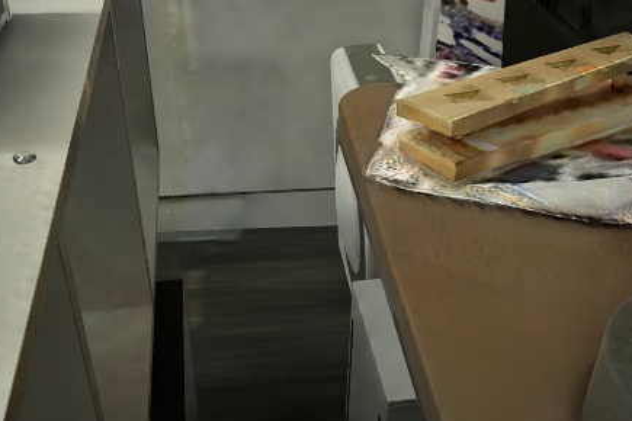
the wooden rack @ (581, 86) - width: 0.067 meters
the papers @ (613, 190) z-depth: 0.475 meters
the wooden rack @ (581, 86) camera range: 0.526 meters
